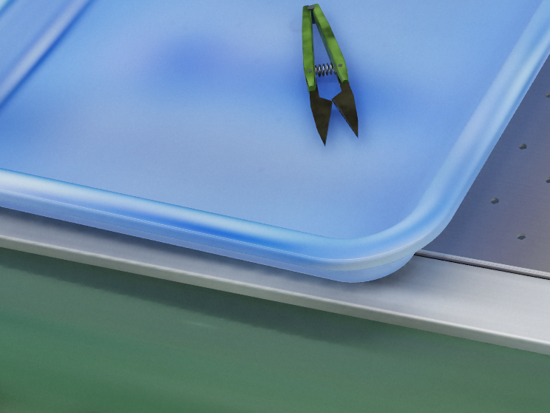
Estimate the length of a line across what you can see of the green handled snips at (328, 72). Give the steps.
Actual span: about 2.1 cm
Edge pixels: (305, 78), (347, 68)
Span in pixels = sqrt((347 - 305)^2 + (78 - 68)^2) = 43 px
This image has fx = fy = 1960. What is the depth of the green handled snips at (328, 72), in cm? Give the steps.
Distance = focal length * actual span / span in pixels = 1960 * 2.1 / 43 = 95.7 cm
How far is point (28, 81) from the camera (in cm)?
101.3
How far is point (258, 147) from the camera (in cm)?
94.9
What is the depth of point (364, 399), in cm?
83.4
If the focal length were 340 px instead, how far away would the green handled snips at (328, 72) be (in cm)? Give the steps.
Distance = focal length * actual span / span in pixels = 340 * 2.1 / 43 = 16.6 cm
